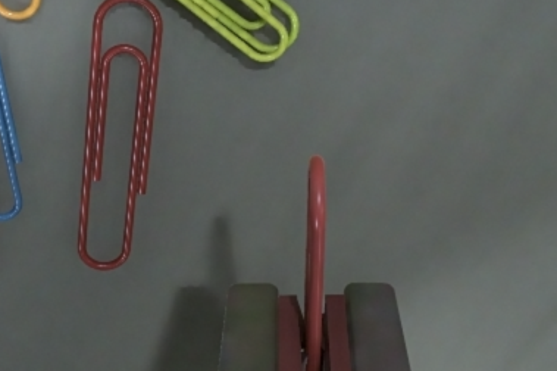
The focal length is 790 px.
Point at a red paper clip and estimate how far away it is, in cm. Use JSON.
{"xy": [156, 46], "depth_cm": 12.2}
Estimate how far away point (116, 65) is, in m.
0.125
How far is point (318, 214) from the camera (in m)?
0.071
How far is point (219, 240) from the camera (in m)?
0.139
